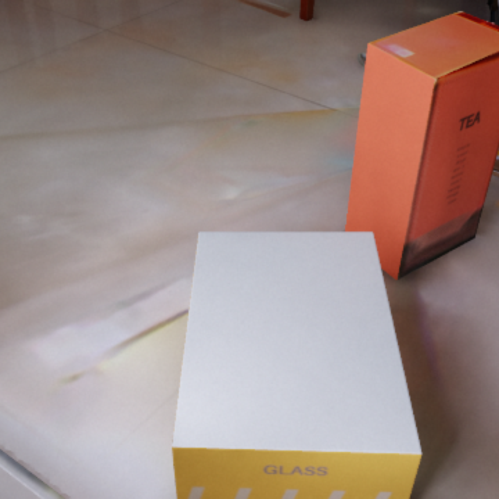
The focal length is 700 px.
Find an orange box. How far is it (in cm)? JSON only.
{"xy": [415, 140], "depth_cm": 79.9}
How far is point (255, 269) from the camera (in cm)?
75.3
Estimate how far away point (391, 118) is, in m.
0.819
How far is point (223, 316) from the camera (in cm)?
69.5
